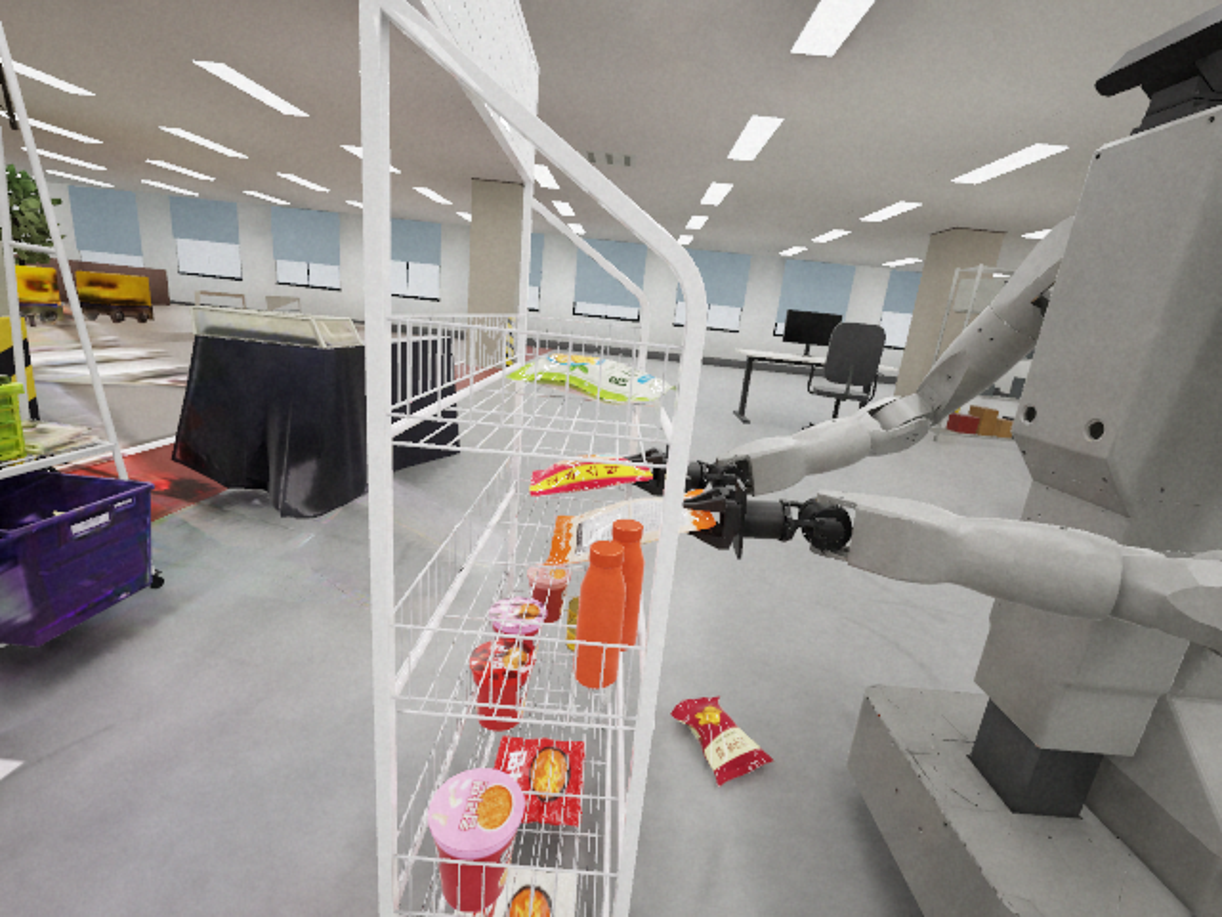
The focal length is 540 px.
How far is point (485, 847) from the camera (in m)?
0.56
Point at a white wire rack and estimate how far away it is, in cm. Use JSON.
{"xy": [505, 115], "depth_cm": 37.7}
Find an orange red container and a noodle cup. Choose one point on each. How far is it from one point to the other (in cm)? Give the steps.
Orange red container: at (606, 606), depth ≈ 54.6 cm
Noodle cup: at (487, 831), depth ≈ 57.5 cm
Offset in the image plane ≈ 27.7 cm
Depth offset = 57.5 − 54.6 = 2.9 cm
Total distance = √(offset in the image plane² + depth offset²) = √(27.7² + 2.9²) = 27.9 cm
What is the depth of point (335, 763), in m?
1.15
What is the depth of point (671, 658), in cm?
162.1
